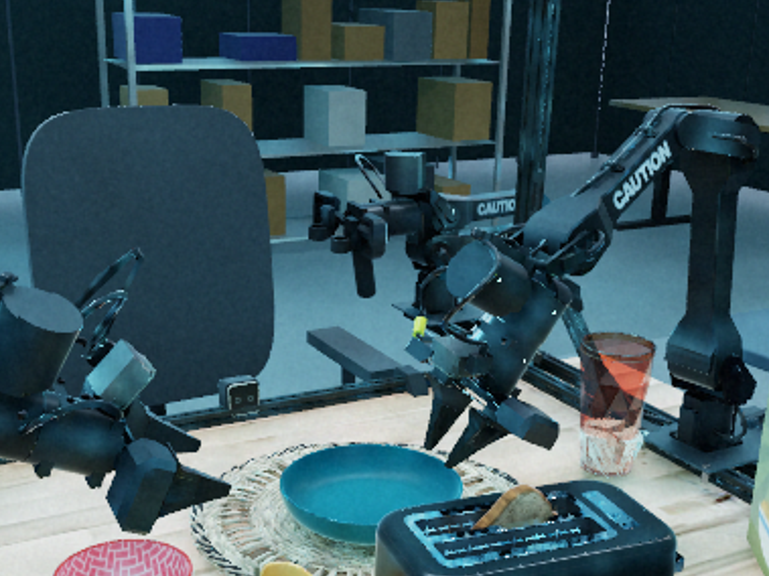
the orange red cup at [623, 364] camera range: 1.2m
